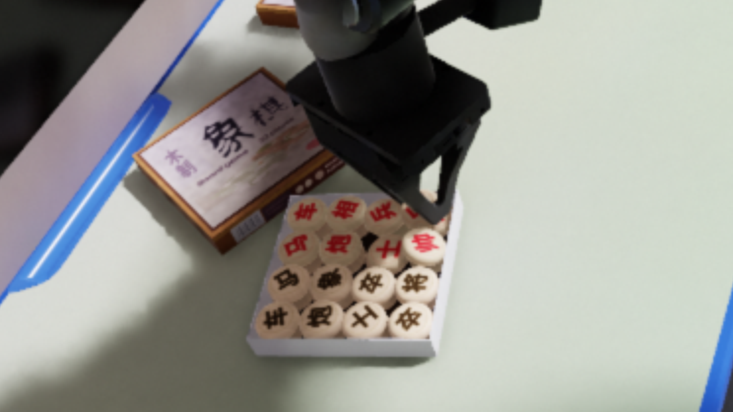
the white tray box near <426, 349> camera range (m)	0.58
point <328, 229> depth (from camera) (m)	0.66
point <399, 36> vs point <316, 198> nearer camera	point <399, 36>
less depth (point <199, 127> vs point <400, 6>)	point <400, 6>
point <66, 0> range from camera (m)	0.74
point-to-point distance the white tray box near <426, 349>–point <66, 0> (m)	0.36
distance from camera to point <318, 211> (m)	0.66
